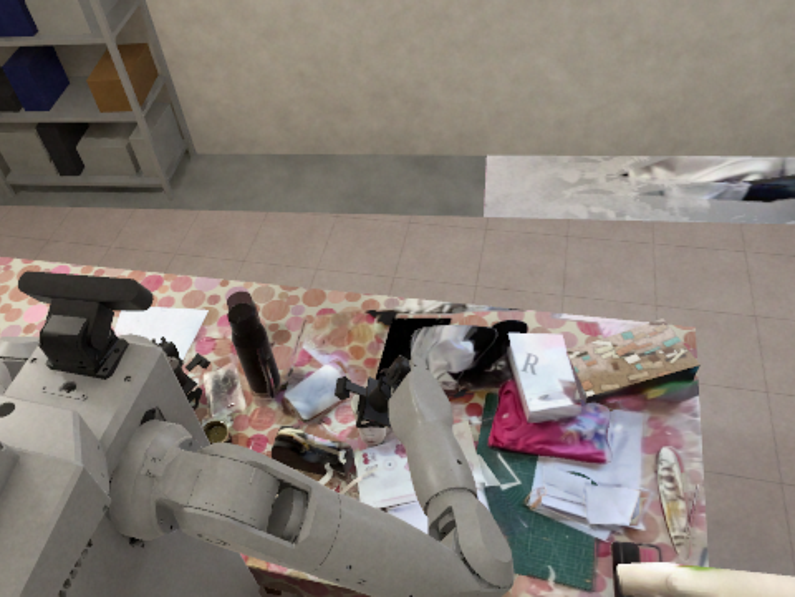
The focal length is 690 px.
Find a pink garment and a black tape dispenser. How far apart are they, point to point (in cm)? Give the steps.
Pink garment: pixel (567, 438), depth ≈ 174.3 cm
Black tape dispenser: pixel (287, 443), depth ≈ 174.1 cm
Gap across the image ≈ 70.3 cm
Depth gap = 174.3 − 174.1 = 0.2 cm
Total distance = √(gap across the image² + depth gap²) = √(70.3² + 0.2²) = 70.3 cm
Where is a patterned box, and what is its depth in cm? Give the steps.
Location: (603, 377)
Edge pixels: (576, 381), (685, 348)
Size in the image = √((685 − 576)² + (381 − 348)²) = 114 px
Real size ≈ 30.1 cm
Depth = focal length × real size ÷ size in the image = 690 × 30.1 ÷ 114 = 182.2 cm
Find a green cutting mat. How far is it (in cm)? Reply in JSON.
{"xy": [532, 556], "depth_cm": 157.8}
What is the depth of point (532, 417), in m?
1.76
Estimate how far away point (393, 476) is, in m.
1.73
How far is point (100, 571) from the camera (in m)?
0.87
